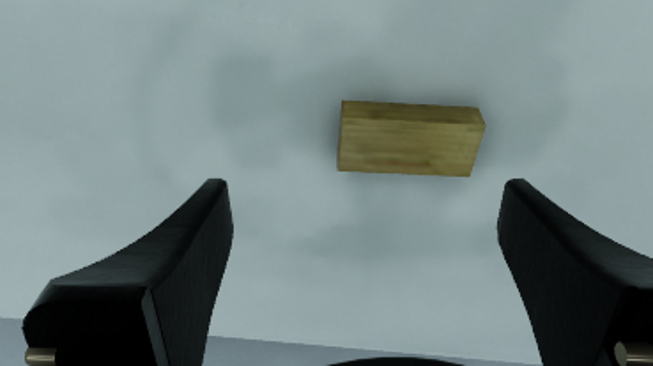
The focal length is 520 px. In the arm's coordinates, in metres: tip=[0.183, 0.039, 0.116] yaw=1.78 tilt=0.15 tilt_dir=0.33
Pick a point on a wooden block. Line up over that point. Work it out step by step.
Wooden block: at (430, 140)
Going straight down, the gripper lands at: (354, 95)
Gap right in the image: about 0.032 m
Gap up in the image: about -0.013 m
Image right, in the arm's axes = (cos(yaw), sin(yaw)) = (cos(1.78), sin(1.78)) = (-0.208, 0.978)
Image up, in the arm's axes = (-sin(yaw), cos(yaw)) = (-0.978, -0.208)
Move = gap right * image right + gap up * image up = 0.032 * (-0.208, 0.978) + (-0.013) * (-0.978, -0.208) = (0.006, 0.034) m
Target = tip + move = (0.183, 0.039) + (0.006, 0.034) = (0.189, 0.073) m
Distance to move = sqrt(0.006^2 + 0.034^2) = 0.035 m
Lined up already (within 0.02 m)? 0.035 >= 0.02, so no
